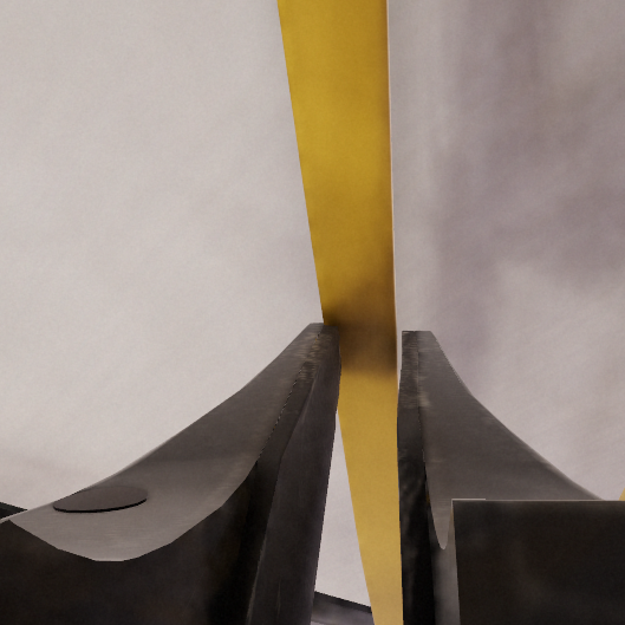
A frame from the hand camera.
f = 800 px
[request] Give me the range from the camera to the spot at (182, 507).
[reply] 2.8 in.
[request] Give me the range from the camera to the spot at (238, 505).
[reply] 3.0 in.
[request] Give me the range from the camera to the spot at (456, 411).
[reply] 3.9 in.
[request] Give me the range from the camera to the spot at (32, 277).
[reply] 7.2 in.
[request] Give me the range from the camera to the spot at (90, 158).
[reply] 6.0 in.
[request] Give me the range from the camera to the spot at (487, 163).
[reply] 5.9 in.
